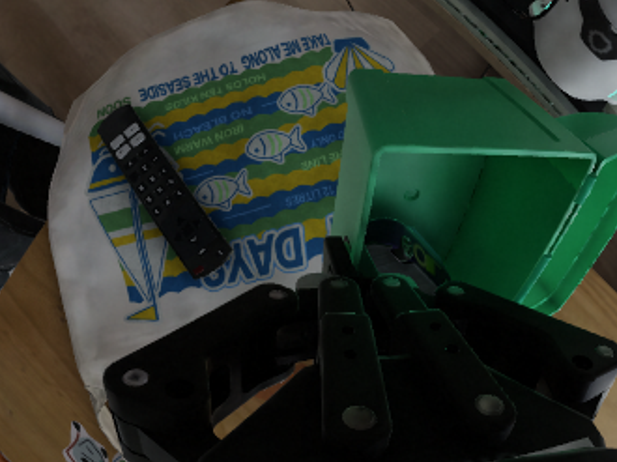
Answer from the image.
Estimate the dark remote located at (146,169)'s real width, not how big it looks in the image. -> 0.035 m
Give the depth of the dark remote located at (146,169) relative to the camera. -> 0.323 m
